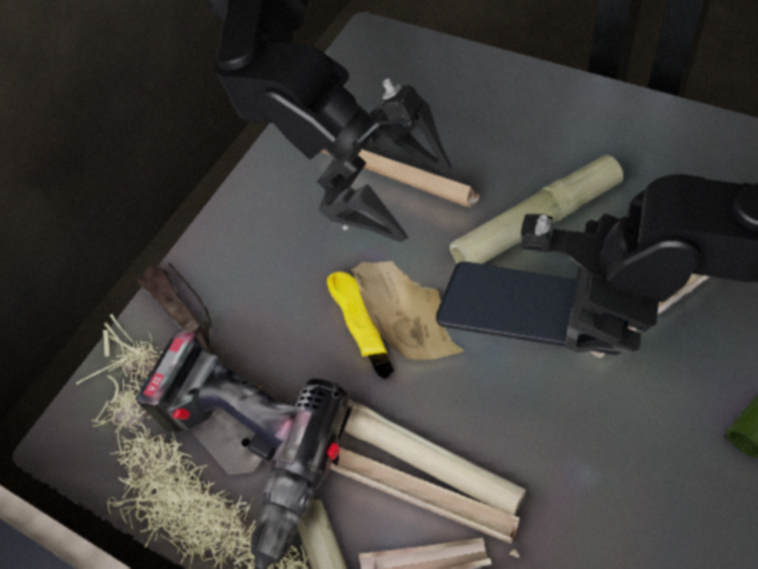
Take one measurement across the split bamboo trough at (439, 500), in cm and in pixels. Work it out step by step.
Real size: about 19.6 cm
Edges: (339, 460), (516, 531)
Size in the image = sqrt((516 - 339)^2 + (531 - 460)^2) = 191 px
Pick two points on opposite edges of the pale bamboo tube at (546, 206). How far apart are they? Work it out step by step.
Real size: about 24.1 cm
Edges: (453, 259), (619, 165)
Size in the image = sqrt((619 - 453)^2 + (259 - 165)^2) = 191 px
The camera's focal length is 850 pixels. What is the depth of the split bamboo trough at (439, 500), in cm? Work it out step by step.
Distance from the camera = focal length * real size / size in the image = 850 * 19.6 / 191 = 87.2 cm
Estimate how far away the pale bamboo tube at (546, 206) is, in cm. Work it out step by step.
Distance from the camera = focal length * real size / size in the image = 850 * 24.1 / 191 = 107.3 cm
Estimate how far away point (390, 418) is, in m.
0.946
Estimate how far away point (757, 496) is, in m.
0.849
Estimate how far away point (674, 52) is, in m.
1.228
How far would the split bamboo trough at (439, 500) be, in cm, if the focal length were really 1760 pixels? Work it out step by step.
Distance from the camera = focal length * real size / size in the image = 1760 * 19.6 / 191 = 180.6 cm
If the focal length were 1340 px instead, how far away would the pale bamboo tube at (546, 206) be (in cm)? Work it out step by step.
Distance from the camera = focal length * real size / size in the image = 1340 * 24.1 / 191 = 169.1 cm
